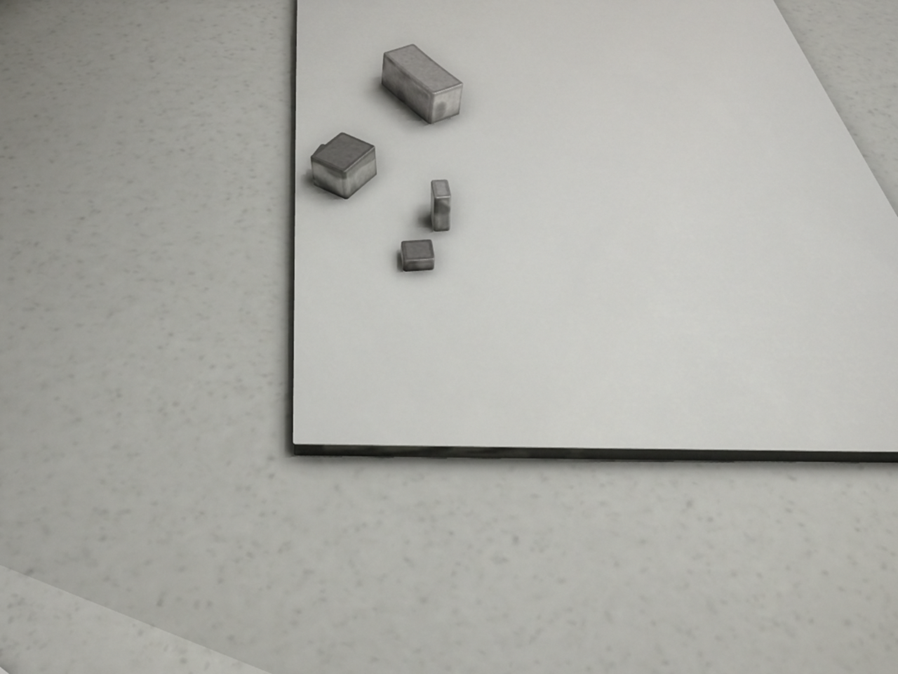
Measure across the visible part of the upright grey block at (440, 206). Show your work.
True size: about 2.4 cm
Edge pixels: (440, 179), (440, 231)
Size in the image = 231 - 179 = 52 px
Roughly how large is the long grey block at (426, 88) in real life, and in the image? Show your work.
True size: about 5.1 cm
Edge pixels: (383, 54), (458, 113)
Size in the image = sqrt((458 - 383)^2 + (113 - 54)^2) = 95 px
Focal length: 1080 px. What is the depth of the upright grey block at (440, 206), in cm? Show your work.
Distance from the camera = focal length * true size / size in the image = 1080 * 2.4 / 52 = 49.8 cm
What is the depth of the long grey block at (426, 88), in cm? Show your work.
Distance from the camera = focal length * true size / size in the image = 1080 * 5.1 / 95 = 58.0 cm
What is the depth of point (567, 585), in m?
0.392
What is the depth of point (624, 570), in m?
0.398
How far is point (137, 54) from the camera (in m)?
0.604
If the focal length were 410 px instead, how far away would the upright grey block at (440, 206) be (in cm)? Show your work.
Distance from the camera = focal length * true size / size in the image = 410 * 2.4 / 52 = 18.9 cm
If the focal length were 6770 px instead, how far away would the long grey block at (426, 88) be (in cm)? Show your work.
Distance from the camera = focal length * true size / size in the image = 6770 * 5.1 / 95 = 363.4 cm
